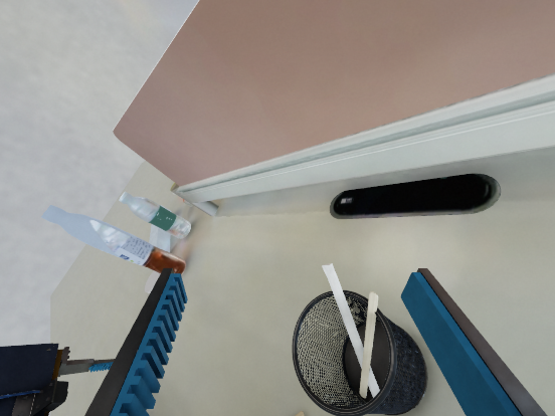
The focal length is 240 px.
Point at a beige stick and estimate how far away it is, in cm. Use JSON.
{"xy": [371, 305], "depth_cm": 19.4}
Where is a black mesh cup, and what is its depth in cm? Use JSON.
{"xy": [392, 380], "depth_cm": 16.5}
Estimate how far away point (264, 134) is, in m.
0.330
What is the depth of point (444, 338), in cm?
7.8
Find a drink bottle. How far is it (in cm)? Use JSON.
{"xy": [116, 246], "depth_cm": 55.1}
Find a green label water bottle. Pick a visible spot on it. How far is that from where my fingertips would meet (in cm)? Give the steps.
Where the fingertips would meet: at (294, 285), depth ≈ 10.0 cm
Green label water bottle: at (156, 210), depth ≈ 70.0 cm
Ahead = object depth - fingertip depth = 70.0 - 10.0 = 60.0 cm
Right of the fingertips ≈ -32.6 cm
Down from the fingertips ≈ -3.2 cm
Distance = √(ahead² + right² + down²) = √(60.0² + (-32.6)² + (-3.2)²) = 68.4 cm
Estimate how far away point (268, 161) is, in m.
0.376
